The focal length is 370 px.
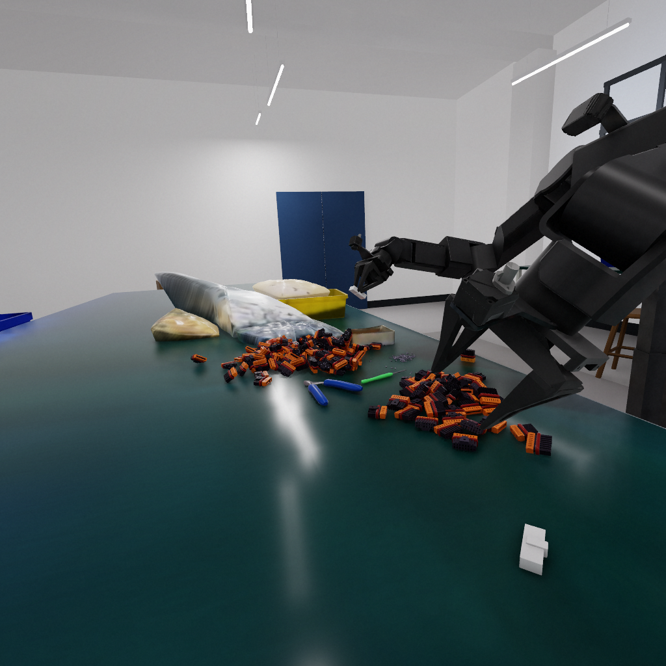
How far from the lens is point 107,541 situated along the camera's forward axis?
1.294ft

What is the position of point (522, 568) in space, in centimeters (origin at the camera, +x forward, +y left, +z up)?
(33.7, -17.1, -21.3)

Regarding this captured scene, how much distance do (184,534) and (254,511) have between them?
2.98 inches

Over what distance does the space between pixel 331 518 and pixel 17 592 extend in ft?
0.97

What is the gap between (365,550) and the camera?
0.37 metres

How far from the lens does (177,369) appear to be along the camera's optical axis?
0.99m

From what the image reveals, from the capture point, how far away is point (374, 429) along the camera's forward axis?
60.9 centimetres

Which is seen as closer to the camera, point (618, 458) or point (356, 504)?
point (356, 504)

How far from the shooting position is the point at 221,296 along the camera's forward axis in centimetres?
143.9

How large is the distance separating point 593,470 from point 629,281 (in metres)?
0.36

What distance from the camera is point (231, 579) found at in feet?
1.12

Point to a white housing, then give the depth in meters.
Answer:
(538, 549), 0.342 meters

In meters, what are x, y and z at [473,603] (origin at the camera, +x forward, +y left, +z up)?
(0.307, -0.116, -0.222)

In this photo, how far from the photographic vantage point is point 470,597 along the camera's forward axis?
1.025 feet

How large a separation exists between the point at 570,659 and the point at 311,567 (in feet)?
0.68

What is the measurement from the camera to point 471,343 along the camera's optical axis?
349 millimetres

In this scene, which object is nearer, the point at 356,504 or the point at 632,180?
the point at 632,180

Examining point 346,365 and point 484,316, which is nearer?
point 484,316
